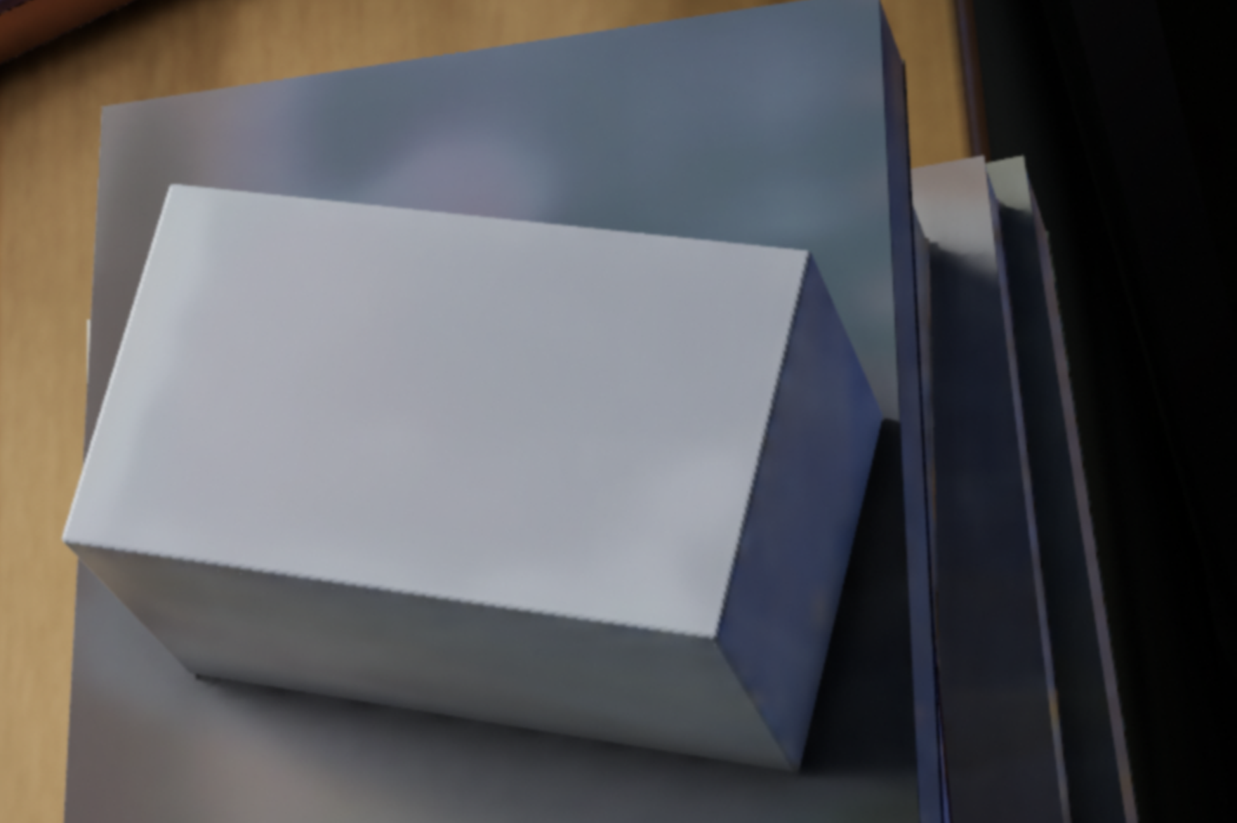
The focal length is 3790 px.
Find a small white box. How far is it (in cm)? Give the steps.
Position in the image: (621, 395)
Endpoints: (104, 397), (858, 520)
Apparent span = sqrt((858 - 104)^2 + (520 - 397)^2) = 764 px
True span ≈ 13.4 cm
Distance = focal length * true span / apparent span = 3790 * 13.4 / 764 = 66.5 cm
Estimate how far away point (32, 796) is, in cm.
90.7
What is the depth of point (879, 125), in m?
0.712
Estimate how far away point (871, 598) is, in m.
0.673
